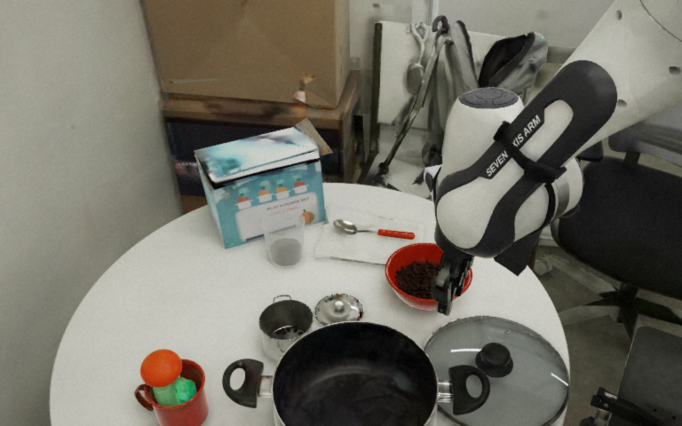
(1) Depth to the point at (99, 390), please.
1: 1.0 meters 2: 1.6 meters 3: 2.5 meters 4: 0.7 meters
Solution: 1
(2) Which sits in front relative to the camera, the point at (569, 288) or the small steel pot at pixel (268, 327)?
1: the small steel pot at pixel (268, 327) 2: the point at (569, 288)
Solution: 1
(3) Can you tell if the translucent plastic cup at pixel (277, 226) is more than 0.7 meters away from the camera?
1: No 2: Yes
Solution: 2
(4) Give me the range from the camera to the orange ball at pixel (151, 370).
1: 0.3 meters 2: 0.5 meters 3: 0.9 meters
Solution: 3
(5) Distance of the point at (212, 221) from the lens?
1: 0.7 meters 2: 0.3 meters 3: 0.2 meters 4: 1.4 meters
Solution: 4
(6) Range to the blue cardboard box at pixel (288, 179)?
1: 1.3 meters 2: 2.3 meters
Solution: 1
